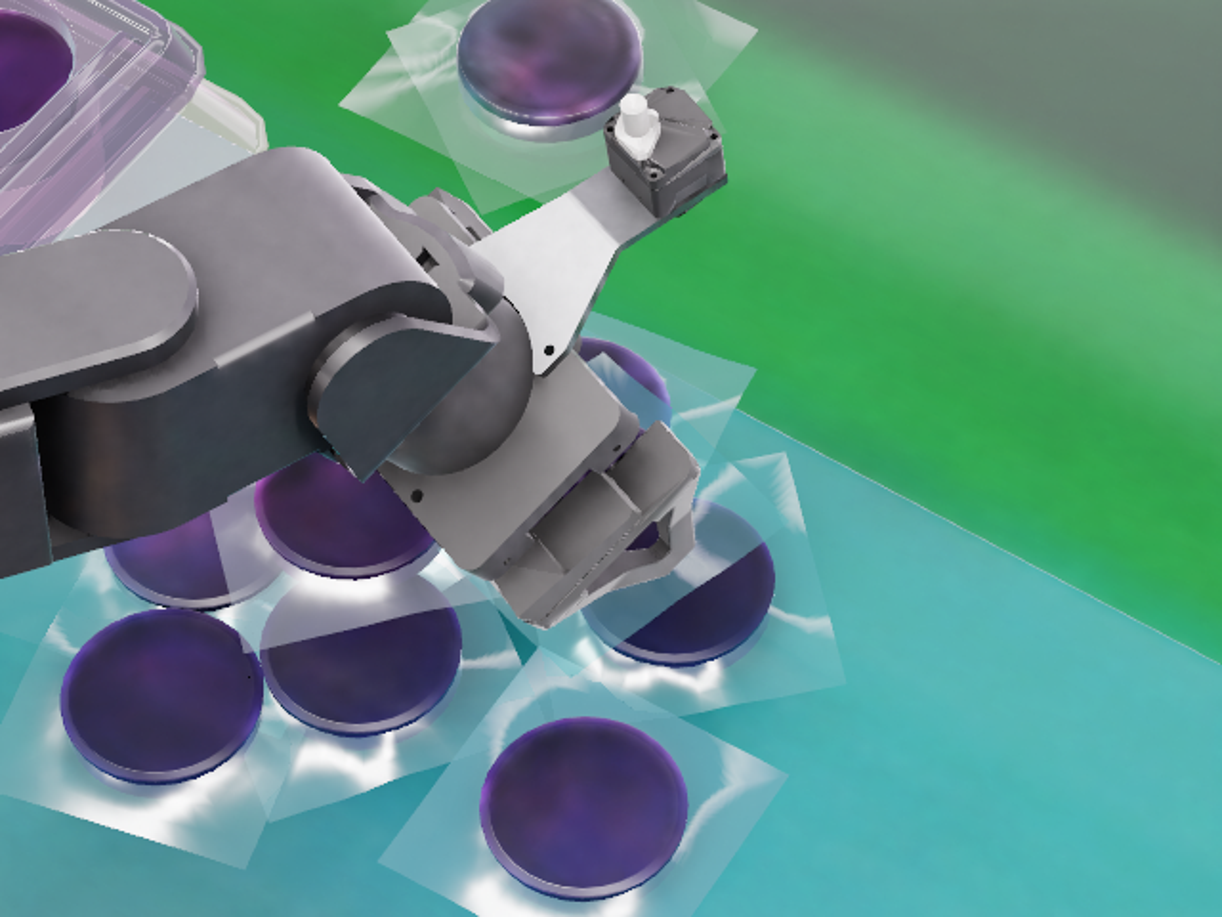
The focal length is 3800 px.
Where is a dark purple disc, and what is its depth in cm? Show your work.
Location: (186, 684)
Opposite edges: (22, 676), (289, 760)
Span in pixels = sqrt((289 - 22)**2 + (760 - 676)**2) = 280 px
True span ~ 8.9 cm
Depth = focal length * true span / span in pixels = 3800 * 8.9 / 280 = 120.8 cm
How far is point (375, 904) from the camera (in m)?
1.132
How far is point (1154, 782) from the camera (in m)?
1.150
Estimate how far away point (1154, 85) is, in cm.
131.2
